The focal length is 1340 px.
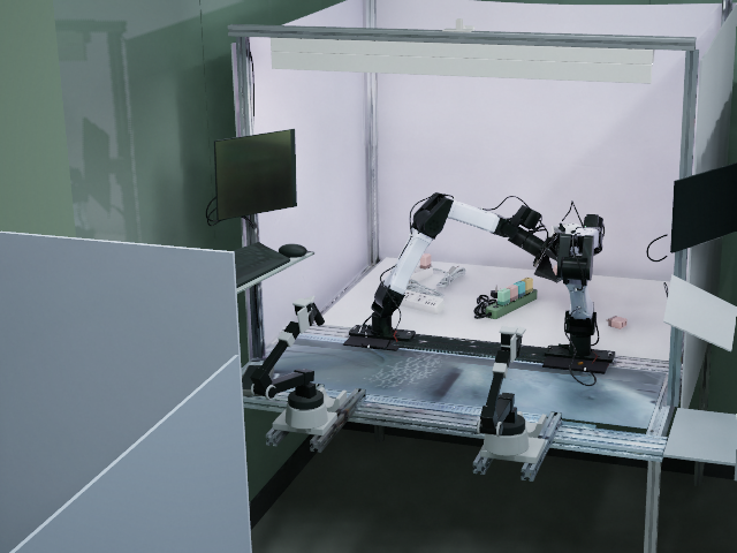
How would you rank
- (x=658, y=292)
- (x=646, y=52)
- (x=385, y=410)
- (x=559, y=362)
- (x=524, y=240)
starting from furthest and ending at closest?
(x=658, y=292), (x=524, y=240), (x=559, y=362), (x=385, y=410), (x=646, y=52)

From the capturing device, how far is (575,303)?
379.8 cm

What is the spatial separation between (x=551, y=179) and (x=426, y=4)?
73.5 cm

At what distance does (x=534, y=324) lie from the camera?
165.32 inches

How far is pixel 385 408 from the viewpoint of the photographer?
11.896 feet

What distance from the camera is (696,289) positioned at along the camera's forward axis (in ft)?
10.872

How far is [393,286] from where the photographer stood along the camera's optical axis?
4.053 m

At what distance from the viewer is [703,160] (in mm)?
3547

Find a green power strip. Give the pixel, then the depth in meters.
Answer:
(495,309), 4.248 meters

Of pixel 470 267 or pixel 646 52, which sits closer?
pixel 646 52

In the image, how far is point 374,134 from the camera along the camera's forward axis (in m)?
4.753

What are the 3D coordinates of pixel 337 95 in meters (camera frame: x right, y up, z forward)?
(-0.103, 0.610, 4.501)

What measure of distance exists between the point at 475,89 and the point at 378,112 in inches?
14.50

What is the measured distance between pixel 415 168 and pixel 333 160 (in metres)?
0.381

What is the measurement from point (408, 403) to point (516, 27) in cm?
150.3

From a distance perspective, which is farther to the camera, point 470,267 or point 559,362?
point 470,267

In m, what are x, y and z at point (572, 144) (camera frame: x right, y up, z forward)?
(0.694, 0.448, 4.544)

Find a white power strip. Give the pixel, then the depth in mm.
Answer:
(424, 305), 4310 mm

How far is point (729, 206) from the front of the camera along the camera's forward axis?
345.4cm
